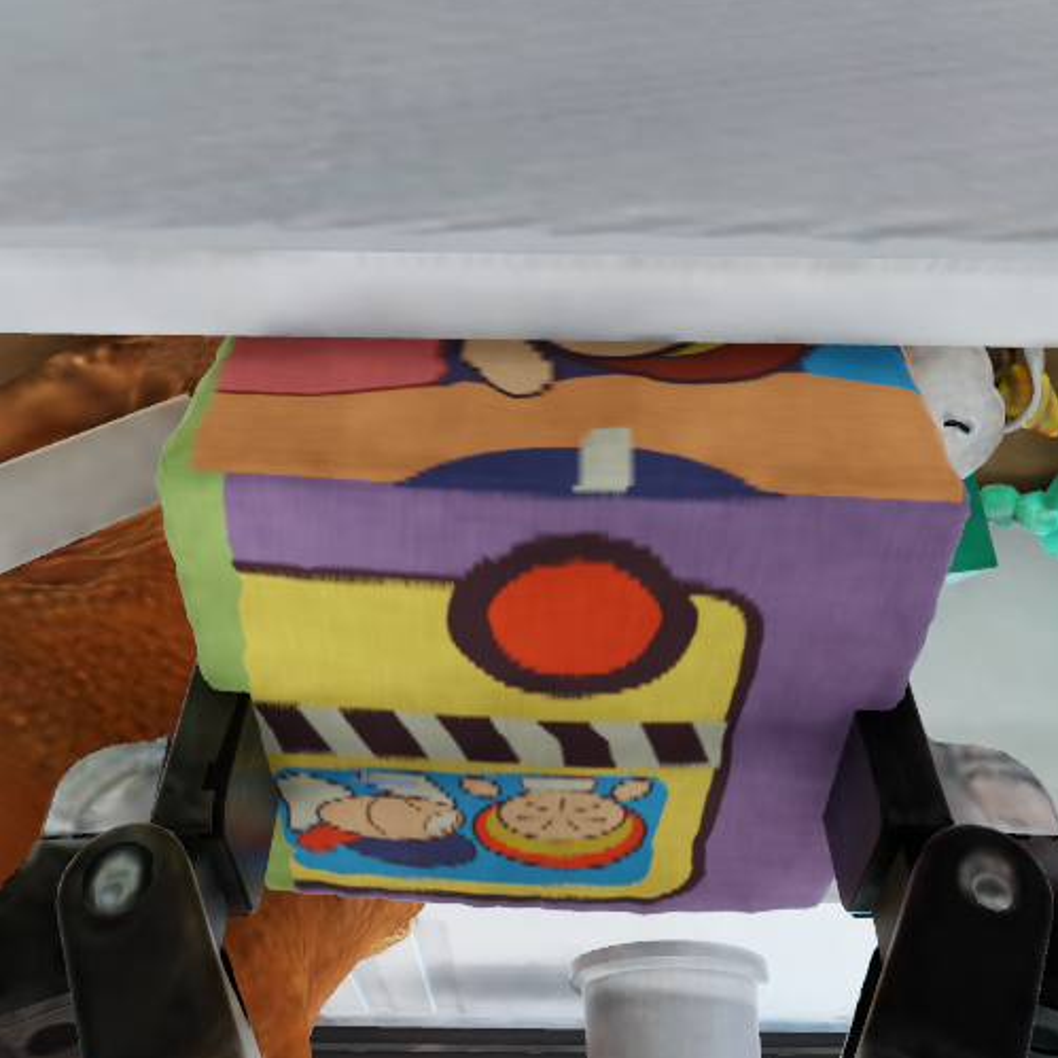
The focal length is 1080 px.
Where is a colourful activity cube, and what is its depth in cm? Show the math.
Position in the image: (726, 567)
Opposite edges: (188, 621), (928, 632)
Size in pixels = sqrt((928 - 188)^2 + (632 - 621)^2) = 740 px
True size: about 7.5 cm
Distance from the camera = focal length * true size / size in pixels = 1080 * 7.5 / 740 = 10.9 cm
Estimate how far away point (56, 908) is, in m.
0.102
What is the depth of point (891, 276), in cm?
10.8
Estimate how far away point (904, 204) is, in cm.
11.2
